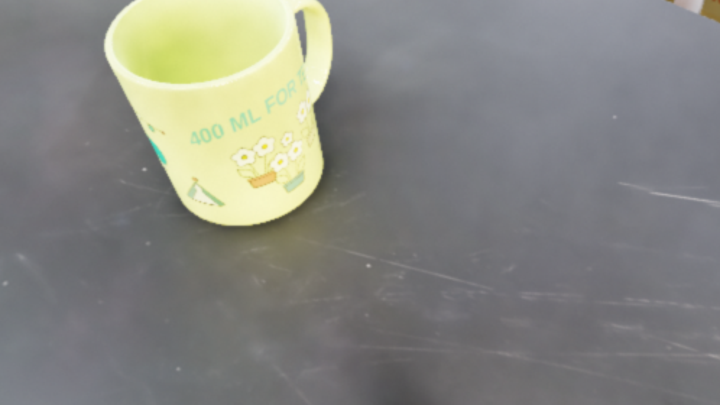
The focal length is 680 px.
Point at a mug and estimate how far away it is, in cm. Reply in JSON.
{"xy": [195, 55], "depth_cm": 36.6}
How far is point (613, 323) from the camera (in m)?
0.333
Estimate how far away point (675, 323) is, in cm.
33.3
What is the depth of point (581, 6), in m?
0.485
